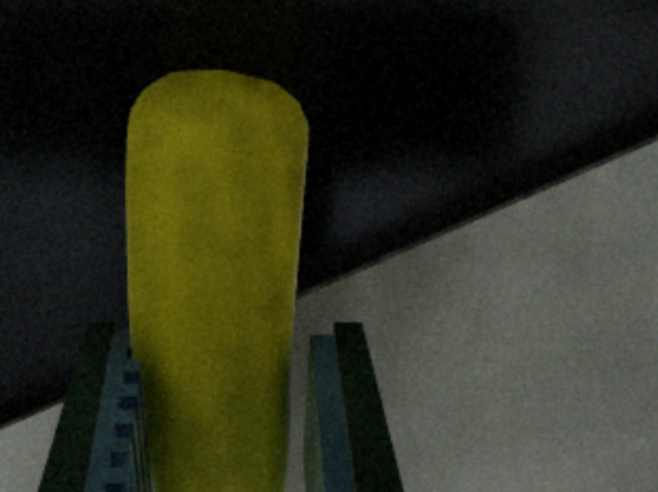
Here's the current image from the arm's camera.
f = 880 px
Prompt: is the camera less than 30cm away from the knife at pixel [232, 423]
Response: Yes

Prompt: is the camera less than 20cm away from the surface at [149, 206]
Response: Yes

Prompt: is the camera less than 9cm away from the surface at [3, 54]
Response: No

